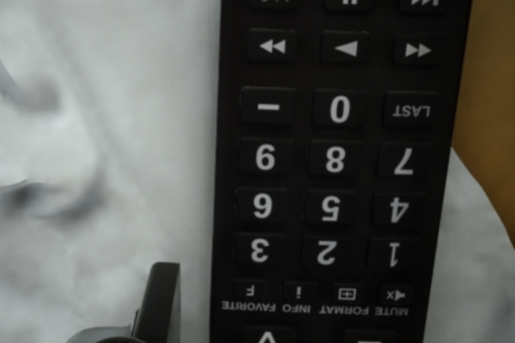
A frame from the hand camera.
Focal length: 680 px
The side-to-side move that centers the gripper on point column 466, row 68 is 3 centimetres right.
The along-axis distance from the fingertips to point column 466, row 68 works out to 1 centimetre.
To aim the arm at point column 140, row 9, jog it 5 centimetres left and 7 centimetres up.
